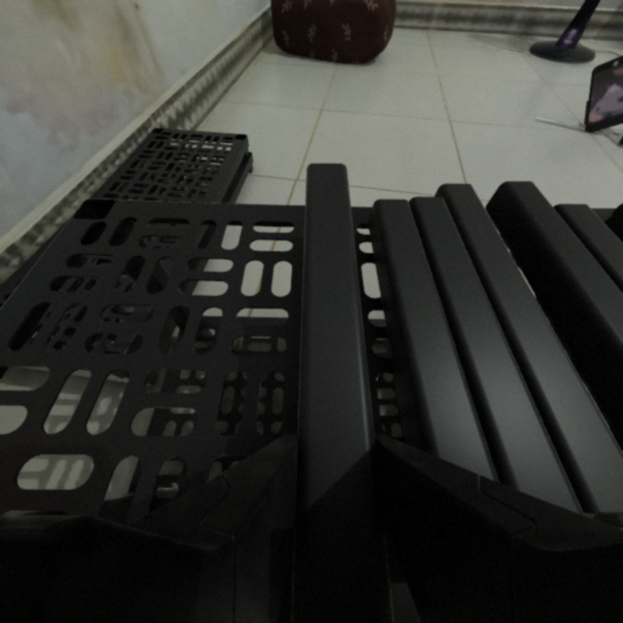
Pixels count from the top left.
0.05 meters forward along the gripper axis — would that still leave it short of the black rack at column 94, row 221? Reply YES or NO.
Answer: YES
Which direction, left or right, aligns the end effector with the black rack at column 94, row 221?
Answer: Left, no doubt.
